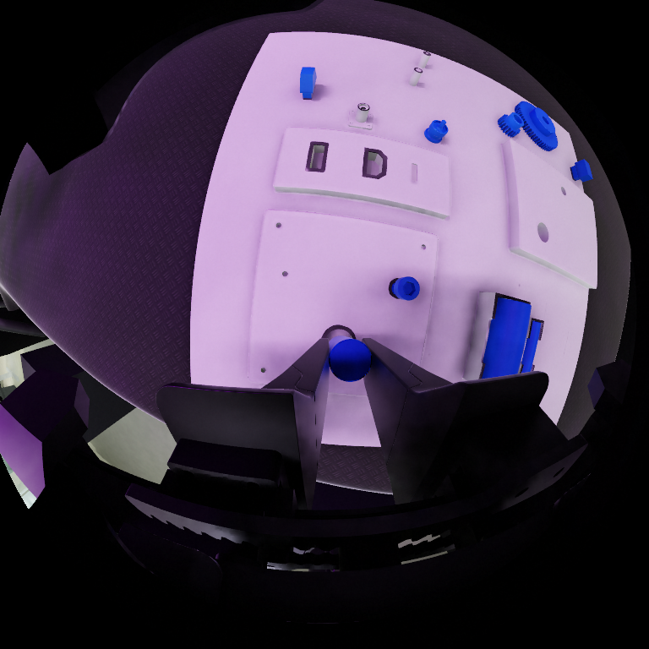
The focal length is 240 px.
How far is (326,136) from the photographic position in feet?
0.41

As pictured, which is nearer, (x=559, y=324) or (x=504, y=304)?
(x=504, y=304)

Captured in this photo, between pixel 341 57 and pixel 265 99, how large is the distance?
0.09m

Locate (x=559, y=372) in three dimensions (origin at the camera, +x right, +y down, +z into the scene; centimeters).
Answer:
(24.7, 5.0, 16.2)

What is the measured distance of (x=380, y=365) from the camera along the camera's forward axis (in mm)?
81

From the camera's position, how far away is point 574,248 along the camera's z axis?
0.13 m

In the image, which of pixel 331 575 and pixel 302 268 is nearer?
pixel 331 575

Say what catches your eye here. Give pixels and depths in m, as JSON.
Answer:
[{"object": "thin blue rod", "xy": [528, 351], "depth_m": 0.144}, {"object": "blue small peg", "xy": [405, 289], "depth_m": 0.127}, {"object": "blue block", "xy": [307, 75], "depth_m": 0.102}, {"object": "blue cylinder peg", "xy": [346, 351], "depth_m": 0.087}]

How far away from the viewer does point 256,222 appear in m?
0.14

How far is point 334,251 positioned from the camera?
13.7 centimetres

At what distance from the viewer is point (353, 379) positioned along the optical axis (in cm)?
8.7

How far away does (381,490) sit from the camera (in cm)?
18.0

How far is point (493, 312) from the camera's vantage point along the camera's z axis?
0.13 meters

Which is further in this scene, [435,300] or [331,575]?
[435,300]

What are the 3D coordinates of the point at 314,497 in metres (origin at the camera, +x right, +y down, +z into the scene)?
(-0.010, 0.182, 0.208)

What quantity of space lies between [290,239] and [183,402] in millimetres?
118

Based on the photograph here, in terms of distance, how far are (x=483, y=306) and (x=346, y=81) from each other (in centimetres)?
20.8

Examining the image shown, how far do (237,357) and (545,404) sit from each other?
0.978 feet
